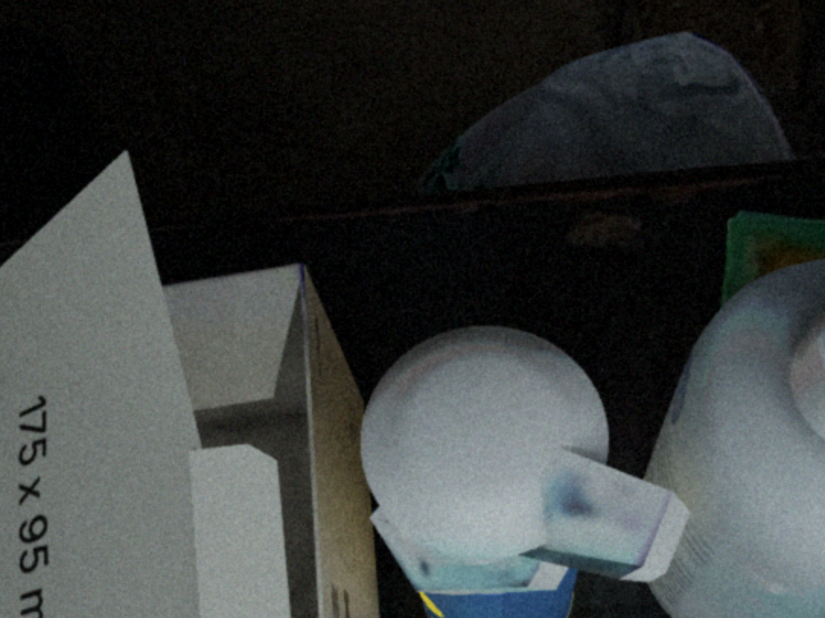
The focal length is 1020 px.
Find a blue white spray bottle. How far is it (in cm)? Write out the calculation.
Position in the image: (451, 500)
Edge pixels: (391, 552), (605, 419)
Size in pixels = √((605 - 391)² + (552 - 419)²) = 252 px
Real size ≈ 5.6 cm
Distance from the camera = focal length · real size / size in pixels = 1020 · 5.6 / 252 = 22.7 cm
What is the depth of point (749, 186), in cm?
42.3
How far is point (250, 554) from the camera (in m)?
0.21
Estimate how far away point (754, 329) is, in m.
0.25
